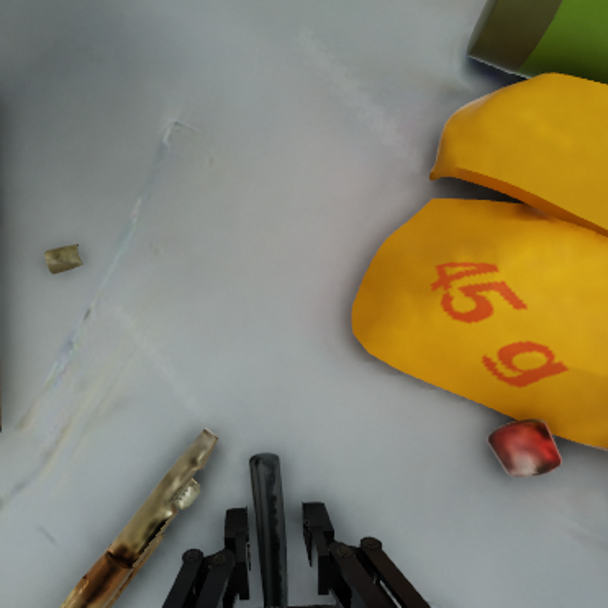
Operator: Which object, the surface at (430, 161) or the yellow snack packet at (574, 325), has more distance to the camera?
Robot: surface at (430, 161)
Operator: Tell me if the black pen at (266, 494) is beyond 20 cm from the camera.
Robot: No.
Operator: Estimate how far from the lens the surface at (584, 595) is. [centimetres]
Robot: 16.7
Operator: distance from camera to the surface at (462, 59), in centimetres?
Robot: 22.3
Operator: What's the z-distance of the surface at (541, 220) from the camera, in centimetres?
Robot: 18.9
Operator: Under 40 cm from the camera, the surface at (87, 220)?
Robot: Yes.
